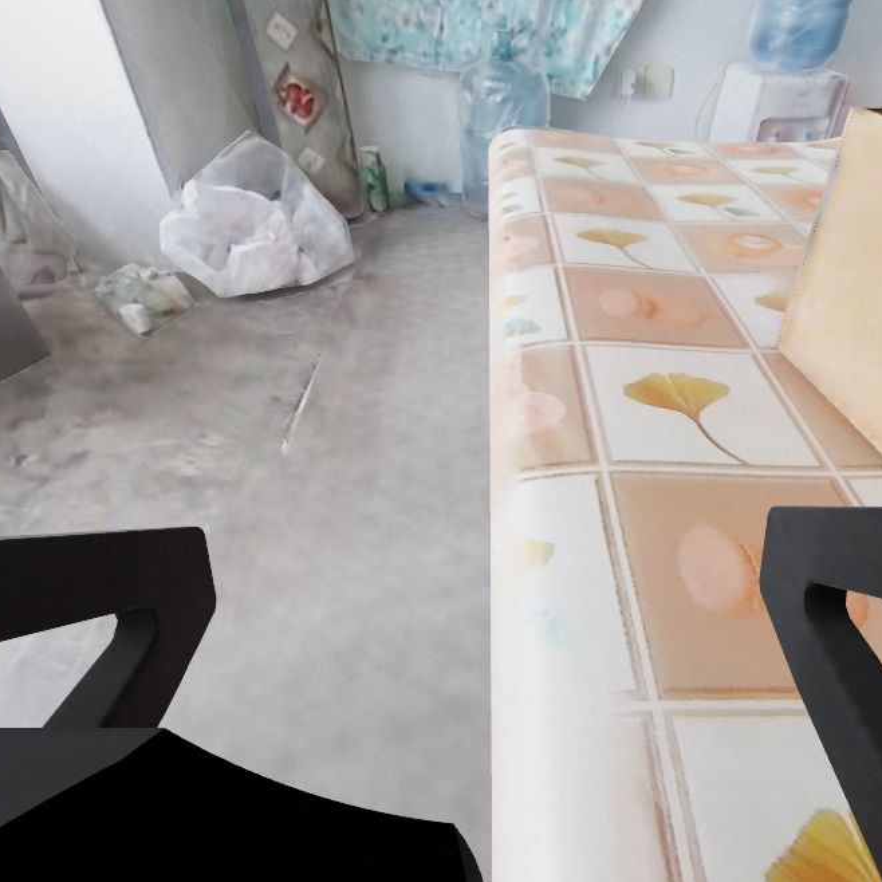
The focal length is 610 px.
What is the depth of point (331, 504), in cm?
93.5
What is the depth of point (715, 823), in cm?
15.3
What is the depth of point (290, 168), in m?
1.445
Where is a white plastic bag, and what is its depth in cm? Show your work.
Pixel: (266, 211)
Opposite edges: (201, 281), (312, 185)
Span in pixels = √((312 - 201)² + (281 - 185)²) = 147 px
True span ≈ 35.7 cm
Distance = focal length × true span / span in pixels = 610 × 35.7 / 147 = 148.1 cm
